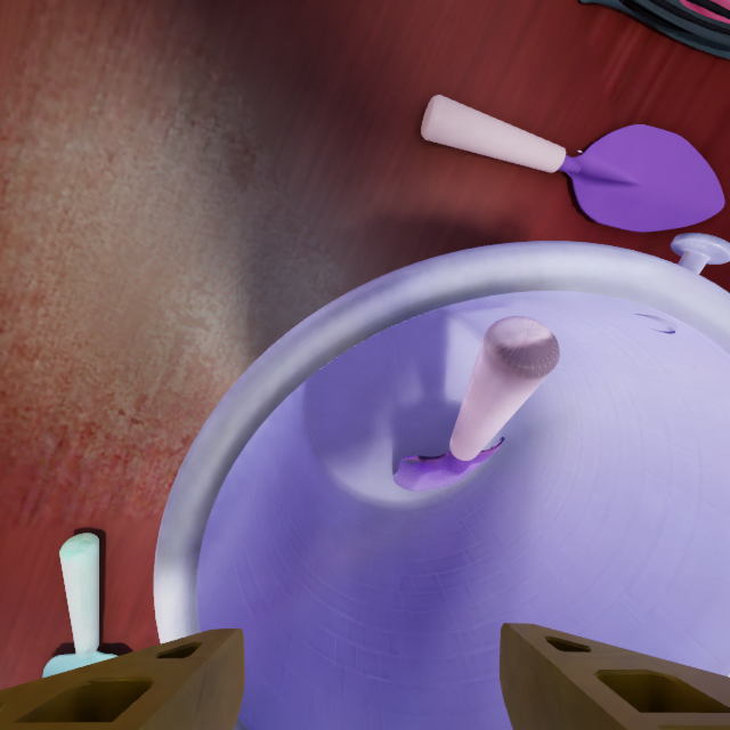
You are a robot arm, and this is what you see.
State whether the pale blue utensil at column 86, row 634 appears left or right of the gripper. Reply in plain English.
Answer:
Left, no doubt.
How much more forward travel do the fingers need to be level with the purple pink pointed trowel at column 607, row 180? Reply in plain English.
Answer:
Around 0.193 m forward.
find the forward offset of point column 641, row 645 from the fingertips along the gripper's pointing direction
Reply in plain English.
Answer:
Point column 641, row 645 is 0.074 m ahead.
If we only count the gripper's forward direction, how far is the purple pink scoop at column 502, row 384 from the fingertips? Reply in plain English.
Answer:
About 0.054 m, forward only.
how much do i slide the jaws over and up or down so they're lined up on the purple pink pointed trowel at column 607, row 180
Reply in plain English.
Answer:
Translate 0.166 m right and 0.175 m up.
how much do we translate the arm in the plane at right angles to the fingers to target the purple pink scoop at column 502, row 384
Reply in plain English.
Answer:
Slide 0.044 m right and 0.048 m up.
How far is the pale blue utensil at column 86, row 634 from where the picture was taken? Reply in plain English.
Answer:
It's about 0.286 m away.
What would it take, sideways and vertically, for the arm to point at point column 574, row 343? Reply in plain English.
Answer:
It needs 0.094 m right and 0.062 m up.
